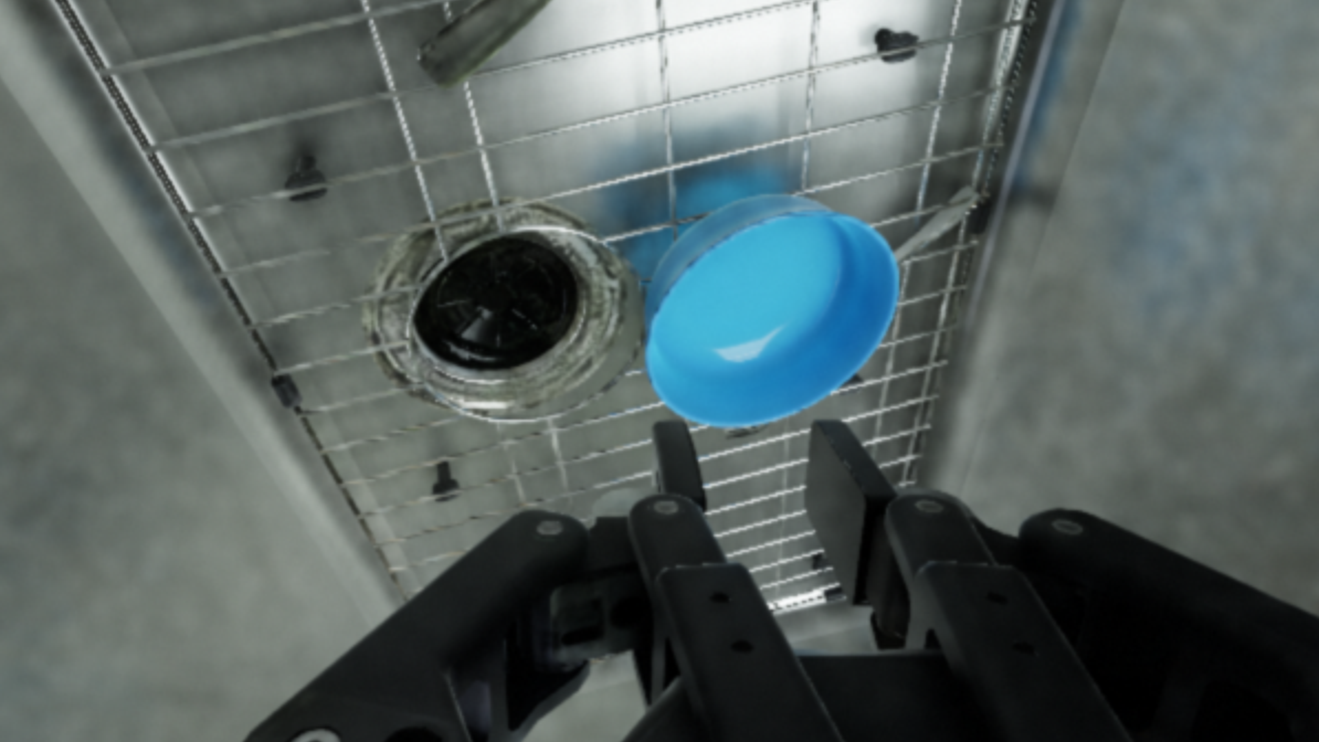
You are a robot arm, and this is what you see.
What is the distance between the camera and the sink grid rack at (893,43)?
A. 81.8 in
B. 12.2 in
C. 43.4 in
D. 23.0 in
B. 12.2 in
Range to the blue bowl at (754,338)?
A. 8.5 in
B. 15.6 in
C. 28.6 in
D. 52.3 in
B. 15.6 in
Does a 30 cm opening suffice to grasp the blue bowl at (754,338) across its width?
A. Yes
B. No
A. Yes
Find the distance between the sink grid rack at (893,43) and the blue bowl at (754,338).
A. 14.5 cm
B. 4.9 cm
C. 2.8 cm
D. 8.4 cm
A. 14.5 cm
